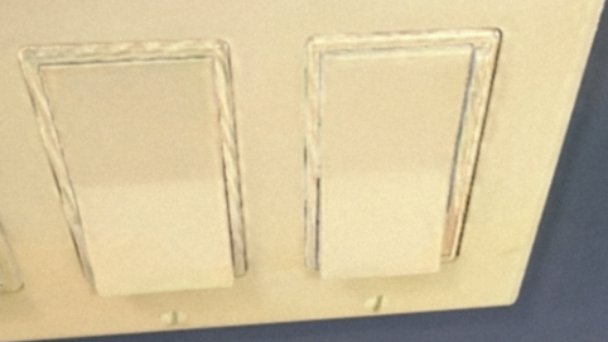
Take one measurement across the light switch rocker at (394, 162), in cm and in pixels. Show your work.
True span: about 2.5 cm
Edges: (320, 161), (452, 163)
Span in pixels = sqrt((452 - 320)^2 + (163 - 161)^2) = 132 px
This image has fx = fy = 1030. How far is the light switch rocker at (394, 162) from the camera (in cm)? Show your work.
Depth = focal length * true span / span in pixels = 1030 * 2.5 / 132 = 19.5 cm
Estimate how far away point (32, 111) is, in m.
0.176
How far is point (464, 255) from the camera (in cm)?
22.6
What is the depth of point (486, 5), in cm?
16.9
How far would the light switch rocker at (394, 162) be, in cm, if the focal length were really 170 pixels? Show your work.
Depth = focal length * true span / span in pixels = 170 * 2.5 / 132 = 3.2 cm
